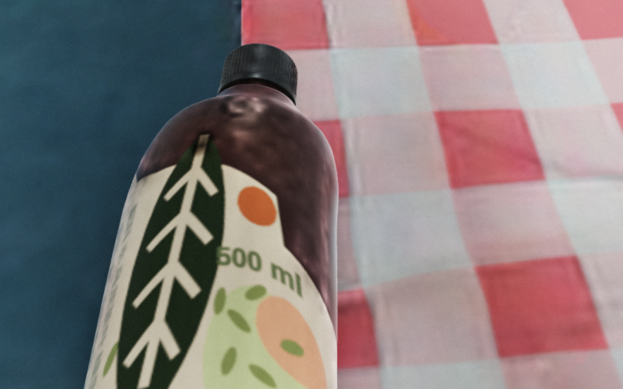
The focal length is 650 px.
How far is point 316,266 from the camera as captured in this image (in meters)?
0.180

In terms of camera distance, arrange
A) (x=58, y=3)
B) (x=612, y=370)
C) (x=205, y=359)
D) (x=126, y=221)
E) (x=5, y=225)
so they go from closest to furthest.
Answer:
(x=205, y=359), (x=126, y=221), (x=612, y=370), (x=5, y=225), (x=58, y=3)

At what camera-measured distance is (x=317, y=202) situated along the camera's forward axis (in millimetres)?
192

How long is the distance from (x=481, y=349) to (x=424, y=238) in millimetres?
47

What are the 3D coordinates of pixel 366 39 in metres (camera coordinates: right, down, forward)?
(0.026, -0.074, 0.310)

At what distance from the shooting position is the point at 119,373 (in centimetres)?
15.4

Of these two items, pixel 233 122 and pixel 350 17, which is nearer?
pixel 233 122

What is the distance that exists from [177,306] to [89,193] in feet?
0.375

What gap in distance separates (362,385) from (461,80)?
0.494 feet

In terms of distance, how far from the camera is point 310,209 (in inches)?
7.37

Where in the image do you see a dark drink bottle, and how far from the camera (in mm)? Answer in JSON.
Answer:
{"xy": [207, 207], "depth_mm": 173}

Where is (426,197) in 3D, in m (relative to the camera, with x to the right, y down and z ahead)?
(0.046, 0.001, 0.260)

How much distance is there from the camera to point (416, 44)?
12.18 inches

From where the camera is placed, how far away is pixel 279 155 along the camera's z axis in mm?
189

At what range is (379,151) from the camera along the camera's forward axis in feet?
0.893

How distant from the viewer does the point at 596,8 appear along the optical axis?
0.330 metres

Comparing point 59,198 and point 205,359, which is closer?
point 205,359

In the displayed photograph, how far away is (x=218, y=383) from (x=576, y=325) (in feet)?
0.471
